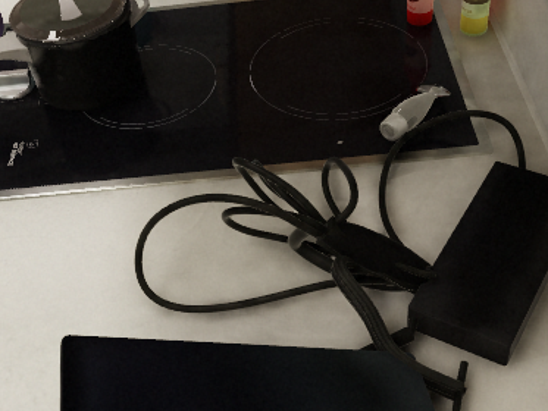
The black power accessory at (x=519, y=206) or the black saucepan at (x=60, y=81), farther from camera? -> The black saucepan is further.
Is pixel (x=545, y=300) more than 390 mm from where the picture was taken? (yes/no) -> Yes
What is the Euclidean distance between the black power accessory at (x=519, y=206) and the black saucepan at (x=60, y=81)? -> About 431 mm.
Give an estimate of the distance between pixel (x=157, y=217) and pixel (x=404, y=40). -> Best guess: 384 mm.
